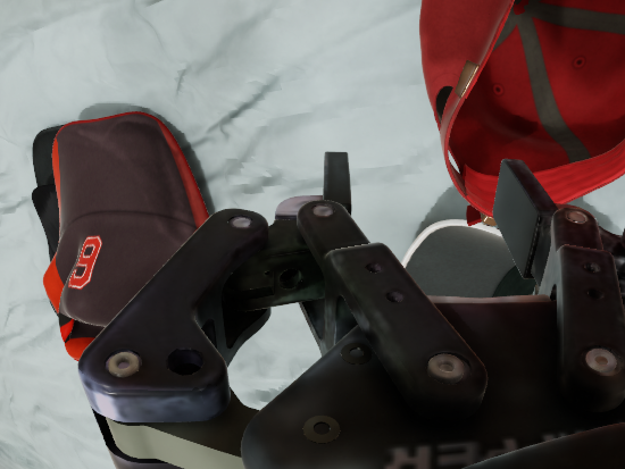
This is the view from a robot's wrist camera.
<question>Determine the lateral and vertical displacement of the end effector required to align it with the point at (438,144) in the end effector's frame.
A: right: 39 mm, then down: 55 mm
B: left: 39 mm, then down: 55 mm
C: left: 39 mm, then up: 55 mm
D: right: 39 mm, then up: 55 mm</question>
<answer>A: right: 39 mm, then down: 55 mm</answer>
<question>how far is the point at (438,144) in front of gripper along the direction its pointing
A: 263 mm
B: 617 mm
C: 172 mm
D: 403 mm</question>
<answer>C: 172 mm</answer>
